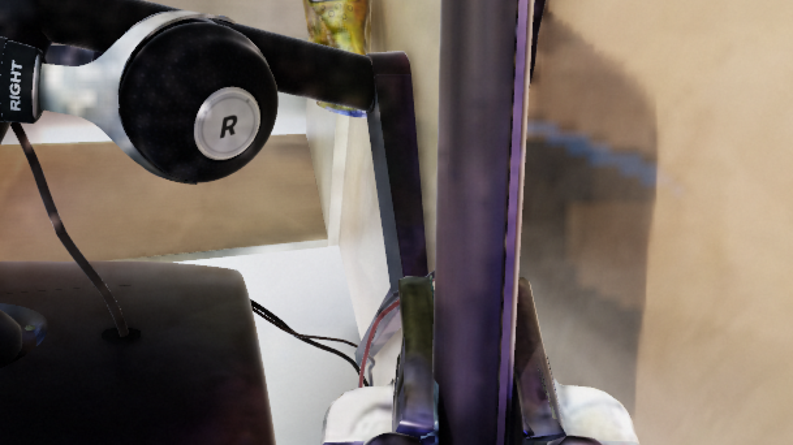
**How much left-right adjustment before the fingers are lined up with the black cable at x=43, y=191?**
260 mm to the left.

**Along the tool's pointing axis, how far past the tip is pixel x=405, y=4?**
~344 mm.

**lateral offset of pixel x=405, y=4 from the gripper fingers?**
18 mm to the left.

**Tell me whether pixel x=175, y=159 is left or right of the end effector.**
Left.

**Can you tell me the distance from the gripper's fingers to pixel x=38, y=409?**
~293 mm.

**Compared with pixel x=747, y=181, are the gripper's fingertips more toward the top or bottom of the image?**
Bottom.

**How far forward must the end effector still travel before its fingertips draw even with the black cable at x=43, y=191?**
~224 mm.

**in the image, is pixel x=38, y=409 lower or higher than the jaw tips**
Lower.

